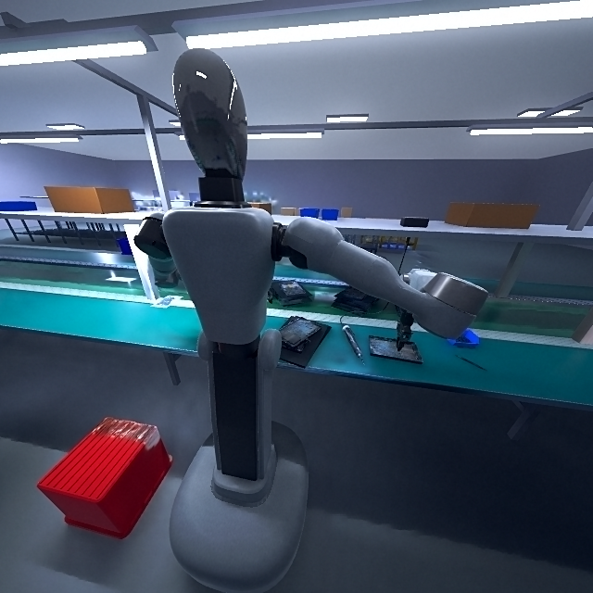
what is distance of the foam mat located at (296, 358) to the camera
(1) 61cm
(2) 87cm
(3) 43cm
-> (2)
i need the depth for the point at (300, 240)
(1) 49cm
(2) 70cm
-> (1)
How much distance lies between the point at (111, 18) and the foam mat located at (296, 358), point to point?
(1) 81cm
(2) 51cm
(3) 32cm
(4) 129cm
-> (4)
how much further is the point at (111, 18) than the point at (199, 263) from the cam
(1) 6cm
(2) 16cm
(3) 26cm
(4) 10cm
-> (2)
What's the z-distance of the point at (133, 277) from the camera?
(1) 92cm
(2) 47cm
(3) 24cm
(4) 179cm
-> (4)
The point at (145, 281) or the point at (296, 355): which one is nearer the camera?
(1) the point at (145, 281)
(2) the point at (296, 355)
-> (2)
